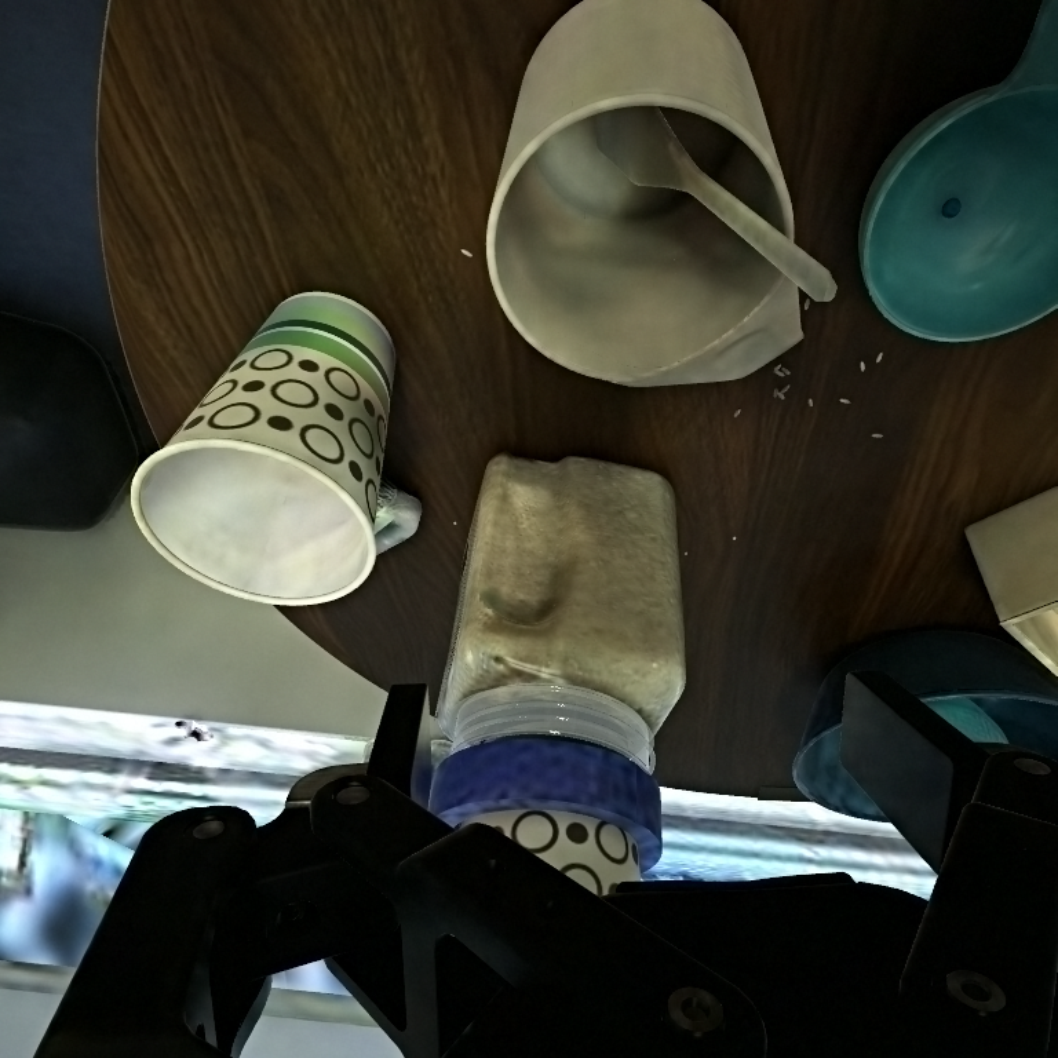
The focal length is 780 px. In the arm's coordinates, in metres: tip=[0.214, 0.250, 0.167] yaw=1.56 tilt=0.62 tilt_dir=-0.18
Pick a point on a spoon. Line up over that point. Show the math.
Spoon: pixel (638, 141)
Where the gripper would land: (625, 236)
Error right in the picture ≈ -0.003 m
Error up in the picture ≈ 0.050 m
Picture right, in the arm's axes = (cos(yaw), sin(yaw)) = (cos(1.56), sin(1.56)) = (0.011, 1.000)
Picture up, in the arm's axes = (-sin(yaw), cos(yaw)) = (-1.000, 0.011)
Move = error right × picture right + error up × picture up = -0.003 × (0.011, 1.000) + 0.050 × (-1.000, 0.011) = (-0.050, -0.002) m
Goal = tip + move = (0.214, 0.250) + (-0.050, -0.002) = (0.164, 0.248) m
Distance to move = √((-0.050)² + (-0.002)²) = 0.050 m
Lined up to begin with (within 0.02 m)? 0.050 ≥ 0.02, so no
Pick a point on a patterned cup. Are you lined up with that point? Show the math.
Patterned cup: pixel (299, 387)
Where the gripper would land: (625, 236)
Error right in the picture ≈ -0.114 m
Error up in the picture ≈ -0.028 m
Picture right, in the arm's axes = (cos(yaw), sin(yaw)) = (cos(1.56), sin(1.56)) = (0.011, 1.000)
Picture up, in the arm's axes = (-sin(yaw), cos(yaw)) = (-1.000, 0.011)
Move = error right × picture right + error up × picture up = -0.114 × (0.011, 1.000) + (-0.028) × (-1.000, 0.011) = (0.027, -0.114) m
Goal = tip + move = (0.214, 0.250) + (0.027, -0.114) = (0.241, 0.136) m
Distance to move = √(0.027² + (-0.114)²) = 0.117 m
Lined up (within 0.02 m)? 0.117 ≥ 0.02, so no
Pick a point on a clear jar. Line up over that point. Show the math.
Clear jar: pixel (532, 547)
Where the gripper would land: (625, 236)
Error right in the picture ≈ -0.028 m
Error up in the picture ≈ -0.124 m
Picture right, in the arm's axes = (cos(yaw), sin(yaw)) = (cos(1.56), sin(1.56)) = (0.011, 1.000)
Picture up, in the arm's axes = (-sin(yaw), cos(yaw)) = (-1.000, 0.011)
Move = error right × picture right + error up × picture up = -0.028 × (0.011, 1.000) + (-0.124) × (-1.000, 0.011) = (0.124, -0.029) m
Goal = tip + move = (0.214, 0.250) + (0.124, -0.029) = (0.338, 0.221) m
Distance to move = √(0.124² + (-0.029)²) = 0.127 m
Lined up to begin with (within 0.02 m)? 0.127 ≥ 0.02, so no
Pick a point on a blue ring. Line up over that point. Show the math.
Blue ring: pixel (517, 777)
Where the gripper would land: (625, 236)
Error right in the picture ≈ -0.025 m
Error up in the picture ≈ -0.129 m
Picture right, in the arm's axes = (cos(yaw), sin(yaw)) = (cos(1.56), sin(1.56)) = (0.011, 1.000)
Picture up, in the arm's axes = (-sin(yaw), cos(yaw)) = (-1.000, 0.011)
Move = error right × picture right + error up × picture up = -0.025 × (0.011, 1.000) + (-0.129) × (-1.000, 0.011) = (0.129, -0.026) m
Goal = tip + move = (0.214, 0.250) + (0.129, -0.026) = (0.343, 0.224) m
Distance to move = √(0.129² + (-0.026)²) = 0.132 m
Lined up to begin with (within 0.02 m)? 0.132 ≥ 0.02, so no
